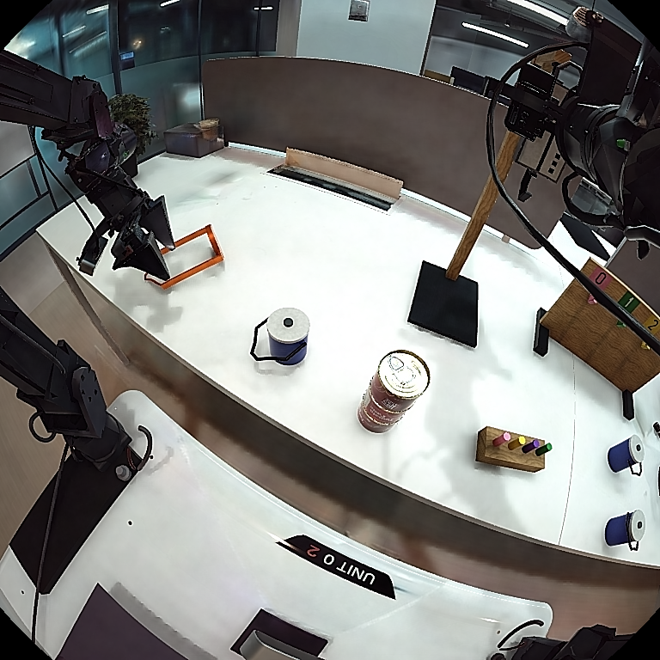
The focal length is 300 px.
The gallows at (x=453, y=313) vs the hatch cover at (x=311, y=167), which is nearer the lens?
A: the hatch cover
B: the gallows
B
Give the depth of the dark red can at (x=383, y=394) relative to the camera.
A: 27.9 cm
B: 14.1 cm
A
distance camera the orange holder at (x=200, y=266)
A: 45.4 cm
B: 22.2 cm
A
